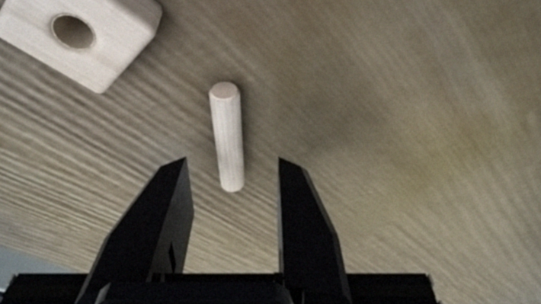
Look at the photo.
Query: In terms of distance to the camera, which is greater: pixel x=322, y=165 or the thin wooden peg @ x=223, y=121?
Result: Farther: pixel x=322, y=165
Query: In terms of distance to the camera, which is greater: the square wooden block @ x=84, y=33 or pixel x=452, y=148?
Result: Farther: pixel x=452, y=148
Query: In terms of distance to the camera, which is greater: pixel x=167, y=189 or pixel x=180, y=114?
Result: Farther: pixel x=180, y=114
